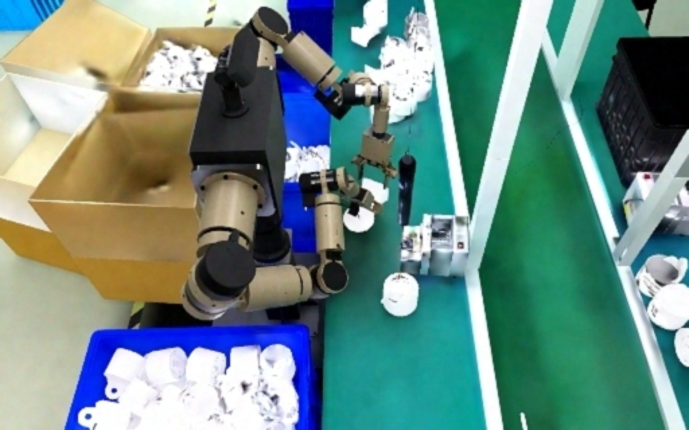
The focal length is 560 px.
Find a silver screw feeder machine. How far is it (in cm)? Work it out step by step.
Position in the image: (439, 257)
Endpoints: (431, 275), (437, 215)
Size in the image = sqrt((437 - 431)^2 + (275 - 215)^2) = 60 px
Actual size: about 17.7 cm
Distance from the camera = focal length * actual size / size in the image = 560 * 17.7 / 60 = 165.2 cm
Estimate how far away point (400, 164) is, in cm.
134.7
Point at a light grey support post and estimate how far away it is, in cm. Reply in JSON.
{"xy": [538, 14], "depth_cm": 100.5}
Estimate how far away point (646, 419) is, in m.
1.410
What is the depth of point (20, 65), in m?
2.503
